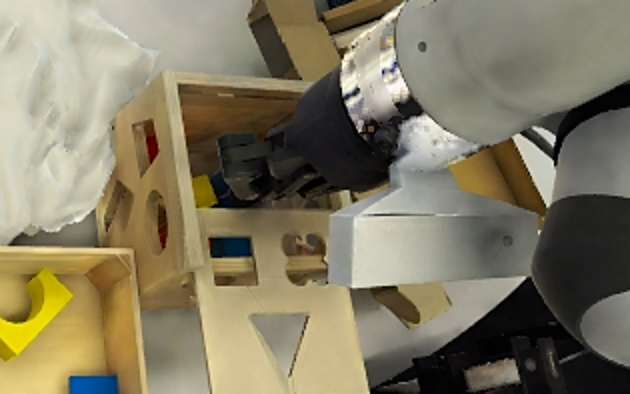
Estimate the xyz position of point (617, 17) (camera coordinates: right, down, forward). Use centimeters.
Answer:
(11.7, -7.2, 38.1)

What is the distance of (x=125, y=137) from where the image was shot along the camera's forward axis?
0.67 m

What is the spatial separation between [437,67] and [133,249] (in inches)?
11.70

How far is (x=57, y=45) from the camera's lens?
69.8 cm

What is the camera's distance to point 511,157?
903 mm

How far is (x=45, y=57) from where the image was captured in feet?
2.25

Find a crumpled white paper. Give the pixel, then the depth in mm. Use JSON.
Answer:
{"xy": [35, 135], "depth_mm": 682}

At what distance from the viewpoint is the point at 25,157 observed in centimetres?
67.5

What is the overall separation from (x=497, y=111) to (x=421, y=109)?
0.04 meters

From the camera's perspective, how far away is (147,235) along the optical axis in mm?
638

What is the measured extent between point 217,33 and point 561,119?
43.8 cm

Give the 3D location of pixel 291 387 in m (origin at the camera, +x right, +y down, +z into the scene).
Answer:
(-0.017, 0.124, 0.613)

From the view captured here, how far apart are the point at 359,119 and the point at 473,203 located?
82 mm

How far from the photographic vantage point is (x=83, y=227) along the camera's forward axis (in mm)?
703

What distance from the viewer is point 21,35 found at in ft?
2.27
